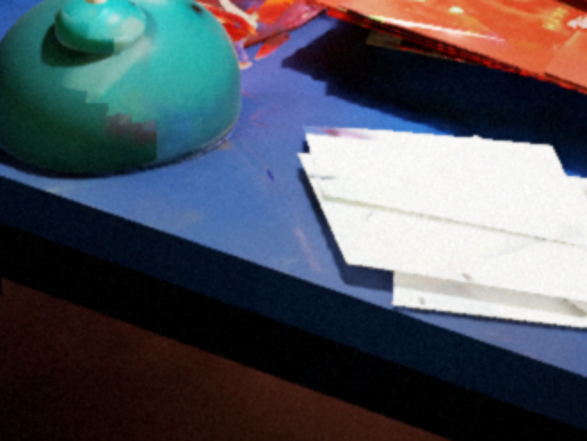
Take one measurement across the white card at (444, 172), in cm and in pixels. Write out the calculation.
Real span ≈ 15.8 cm
Endpoints: (307, 145), (576, 198)
Span in the image = √((576 - 307)² + (198 - 145)²) = 274 px
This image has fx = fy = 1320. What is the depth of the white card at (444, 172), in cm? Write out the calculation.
Depth = focal length × real span / span in the image = 1320 × 15.8 / 274 = 76.1 cm
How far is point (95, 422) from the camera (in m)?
1.225
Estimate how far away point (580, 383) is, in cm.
64.0
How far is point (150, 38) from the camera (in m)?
0.740
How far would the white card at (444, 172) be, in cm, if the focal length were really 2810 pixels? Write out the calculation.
Depth = focal length × real span / span in the image = 2810 × 15.8 / 274 = 162.0 cm
